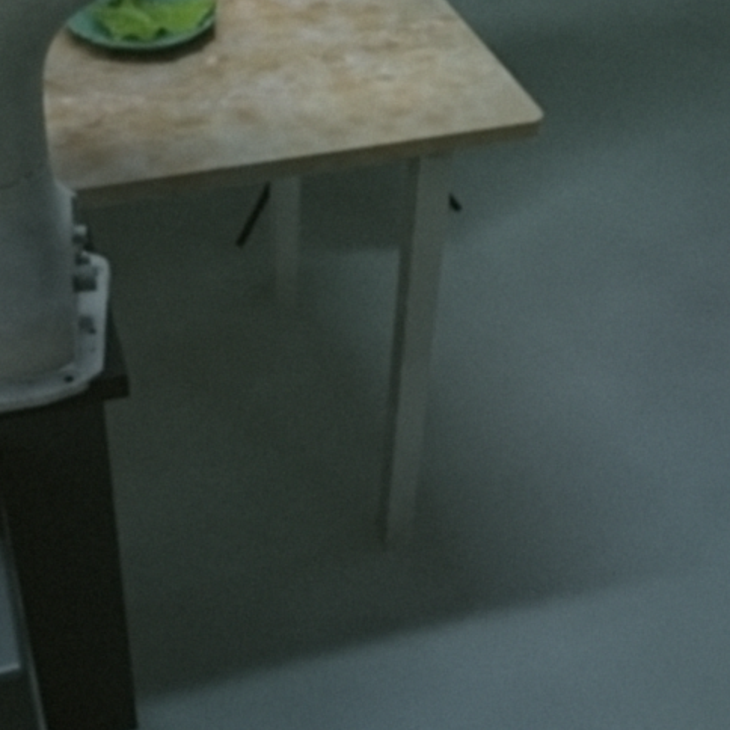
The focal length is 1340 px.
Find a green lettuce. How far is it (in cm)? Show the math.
Location: (130, 12)
Edges: (95, 14), (209, 9)
Size in pixels = sqrt((209 - 95)^2 + (14 - 9)^2) = 114 px
Actual size: about 13.0 cm
Depth = focal length * actual size / size in pixels = 1340 * 13.0 / 114 = 152.8 cm
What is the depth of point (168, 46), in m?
1.493
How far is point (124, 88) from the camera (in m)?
1.450
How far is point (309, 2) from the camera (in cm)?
162.3
